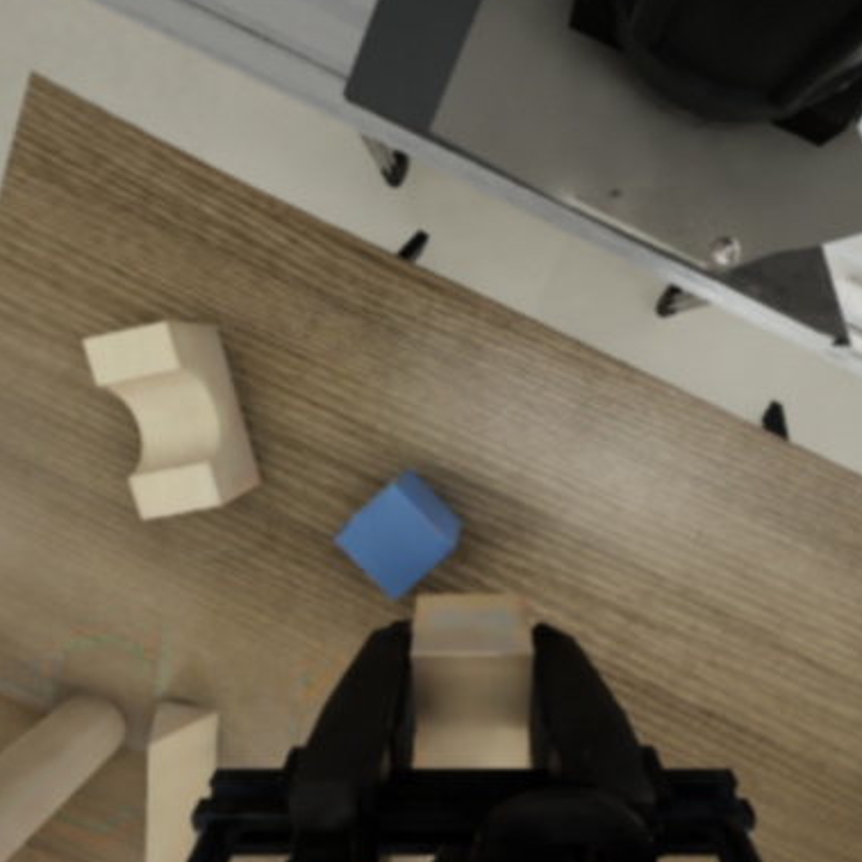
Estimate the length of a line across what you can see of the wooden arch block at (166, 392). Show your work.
Physical size: about 6.0 cm
Edges: (147, 325), (200, 508)
Size in pixels = sqrt((200 - 147)^2 + (508 - 325)^2) = 191 px
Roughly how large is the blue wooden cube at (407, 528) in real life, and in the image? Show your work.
Physical size: about 3.8 cm
Edges: (364, 572), (438, 498)
Size in pixels = sqrt((438 - 364)^2 + (572 - 498)^2) = 105 px
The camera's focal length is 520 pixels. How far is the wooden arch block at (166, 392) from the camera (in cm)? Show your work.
Depth = focal length * physical size / size in pixels = 520 * 6.0 / 191 = 16.3 cm
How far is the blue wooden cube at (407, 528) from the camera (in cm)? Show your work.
Depth = focal length * physical size / size in pixels = 520 * 3.8 / 105 = 18.8 cm
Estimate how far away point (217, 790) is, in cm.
10.0
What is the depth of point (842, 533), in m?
0.20
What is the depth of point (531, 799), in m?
0.08
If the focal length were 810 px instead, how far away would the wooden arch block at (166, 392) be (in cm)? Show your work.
Depth = focal length * physical size / size in pixels = 810 * 6.0 / 191 = 25.4 cm
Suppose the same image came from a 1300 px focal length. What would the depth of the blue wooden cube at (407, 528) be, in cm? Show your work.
Depth = focal length * physical size / size in pixels = 1300 * 3.8 / 105 = 47.0 cm
